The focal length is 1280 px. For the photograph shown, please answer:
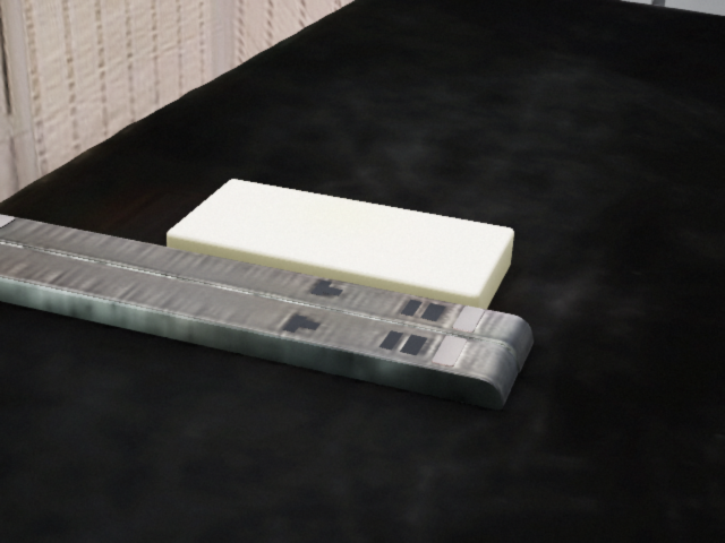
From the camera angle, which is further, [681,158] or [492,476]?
[681,158]

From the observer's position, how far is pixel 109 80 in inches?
43.46

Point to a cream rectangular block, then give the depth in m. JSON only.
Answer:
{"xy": [307, 246], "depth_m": 0.595}

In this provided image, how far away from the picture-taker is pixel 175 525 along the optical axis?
435 millimetres

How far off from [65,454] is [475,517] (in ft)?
0.496

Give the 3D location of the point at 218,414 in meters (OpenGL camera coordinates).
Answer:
(-0.056, -0.056, -0.499)

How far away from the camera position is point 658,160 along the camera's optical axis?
2.560ft

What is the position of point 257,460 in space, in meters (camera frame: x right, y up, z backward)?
(-0.039, -0.070, -0.472)

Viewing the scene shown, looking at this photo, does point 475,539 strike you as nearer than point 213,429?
Yes

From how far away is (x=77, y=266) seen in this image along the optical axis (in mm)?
577

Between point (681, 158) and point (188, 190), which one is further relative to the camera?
point (681, 158)

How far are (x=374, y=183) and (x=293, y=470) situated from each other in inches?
11.16

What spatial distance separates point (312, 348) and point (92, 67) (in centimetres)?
60.9

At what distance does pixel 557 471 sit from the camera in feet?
1.562

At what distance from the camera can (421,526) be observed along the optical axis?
1.449 feet

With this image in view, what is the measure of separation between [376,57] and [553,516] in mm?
555

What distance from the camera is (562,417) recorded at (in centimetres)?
51.0

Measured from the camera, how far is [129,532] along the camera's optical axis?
0.431m
